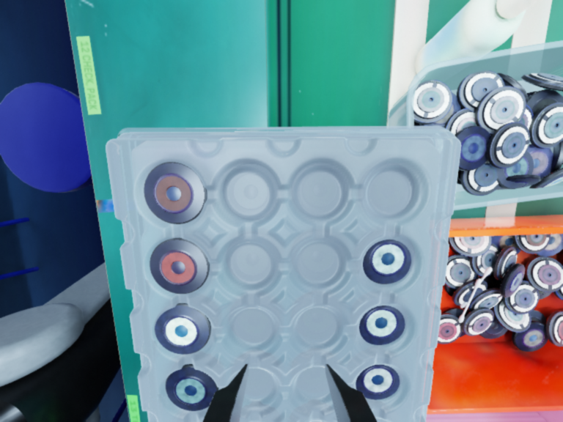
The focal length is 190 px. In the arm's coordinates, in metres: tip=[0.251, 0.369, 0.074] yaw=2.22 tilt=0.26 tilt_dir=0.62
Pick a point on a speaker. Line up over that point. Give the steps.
Speaker: at (393, 256)
Where the gripper would land: (286, 328)
Offset right in the image ≈ 0.095 m
Offset up in the image ≈ 0.069 m
Image right, in the arm's axes = (cos(yaw), sin(yaw)) = (cos(2.22), sin(2.22)) = (-0.605, 0.797)
Image up, in the arm's axes = (-sin(yaw), cos(yaw)) = (-0.797, -0.605)
Move = offset right × image right + offset up × image up = 0.095 × (-0.605, 0.797) + 0.069 × (-0.797, -0.605) = (-0.112, 0.034) m
Goal = tip + move = (0.251, 0.369) + (-0.112, 0.034) = (0.139, 0.403) m
Distance to move = √((-0.112)² + 0.034²) = 0.117 m
Lined up already (within 0.02 m)? 0.117 ≥ 0.02, so no
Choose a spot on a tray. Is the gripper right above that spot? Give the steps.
Tray: at (298, 304)
Where the gripper would land: (286, 328)
Offset right in the image ≈ 0.011 m
Offset up in the image ≈ 0.027 m
Image right, in the arm's axes = (cos(yaw), sin(yaw)) = (cos(2.22), sin(2.22)) = (-0.605, 0.797)
Image up, in the arm's axes = (-sin(yaw), cos(yaw)) = (-0.797, -0.605)
Move = offset right × image right + offset up × image up = 0.011 × (-0.605, 0.797) + 0.027 × (-0.797, -0.605) = (-0.028, -0.008) m
Goal = tip + move = (0.251, 0.369) + (-0.028, -0.008) = (0.223, 0.361) m
Distance to move = √((-0.028)² + (-0.008)²) = 0.029 m
Lined up (within 0.02 m)? 0.029 ≥ 0.02, so no
